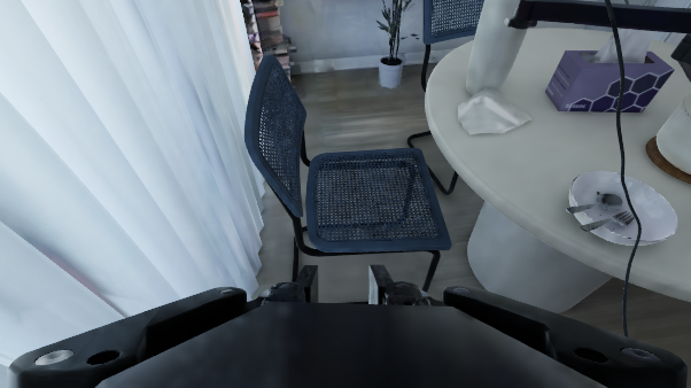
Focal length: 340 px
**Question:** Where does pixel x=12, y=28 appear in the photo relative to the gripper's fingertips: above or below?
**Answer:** Above

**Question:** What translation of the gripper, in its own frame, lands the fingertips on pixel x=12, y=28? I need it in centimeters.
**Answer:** left: 34.0, up: 21.1, forward: 19.6

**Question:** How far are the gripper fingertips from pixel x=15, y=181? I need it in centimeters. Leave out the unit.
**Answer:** 37.8

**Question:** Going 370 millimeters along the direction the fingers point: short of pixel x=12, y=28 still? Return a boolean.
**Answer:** False

